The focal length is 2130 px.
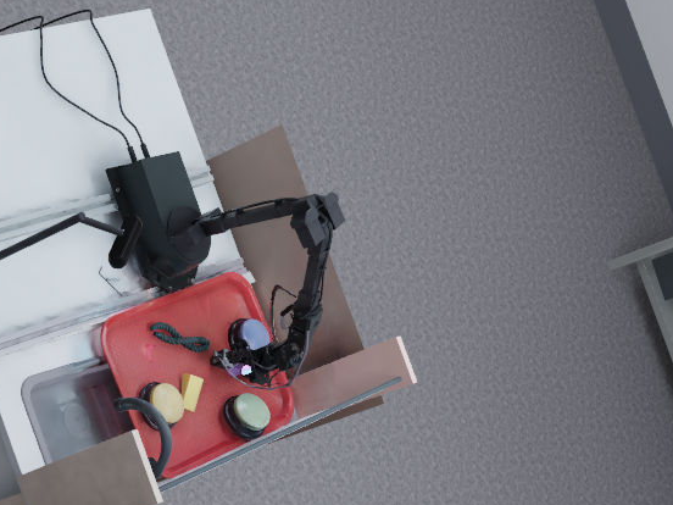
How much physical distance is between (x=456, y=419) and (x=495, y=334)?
0.334 meters

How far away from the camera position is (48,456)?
354.0 centimetres

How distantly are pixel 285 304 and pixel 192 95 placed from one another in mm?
1295

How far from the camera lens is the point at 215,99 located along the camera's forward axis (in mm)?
5244

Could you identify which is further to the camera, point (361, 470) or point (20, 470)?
point (361, 470)

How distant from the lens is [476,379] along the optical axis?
18.567 ft

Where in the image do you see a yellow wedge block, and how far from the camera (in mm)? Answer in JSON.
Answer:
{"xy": [190, 388], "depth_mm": 3800}

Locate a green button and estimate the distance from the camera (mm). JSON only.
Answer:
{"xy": [251, 426], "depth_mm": 3835}

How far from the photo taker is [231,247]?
13.268 ft

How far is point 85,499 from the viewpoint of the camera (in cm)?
339.1

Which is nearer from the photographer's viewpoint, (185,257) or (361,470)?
(185,257)

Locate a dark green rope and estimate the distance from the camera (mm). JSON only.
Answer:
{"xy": [174, 333], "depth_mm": 3820}

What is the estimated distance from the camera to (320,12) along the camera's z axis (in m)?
5.649

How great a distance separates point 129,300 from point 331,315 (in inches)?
15.69

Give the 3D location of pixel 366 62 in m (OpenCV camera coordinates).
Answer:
(0.080, -0.509, 5.730)

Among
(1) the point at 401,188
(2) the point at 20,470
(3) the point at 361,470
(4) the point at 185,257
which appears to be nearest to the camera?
(2) the point at 20,470

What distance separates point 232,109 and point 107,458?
2053 millimetres

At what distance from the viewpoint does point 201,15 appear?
5.303m

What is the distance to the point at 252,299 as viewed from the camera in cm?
398.9

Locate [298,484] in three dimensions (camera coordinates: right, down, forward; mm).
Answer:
(-91, 549, 5044)
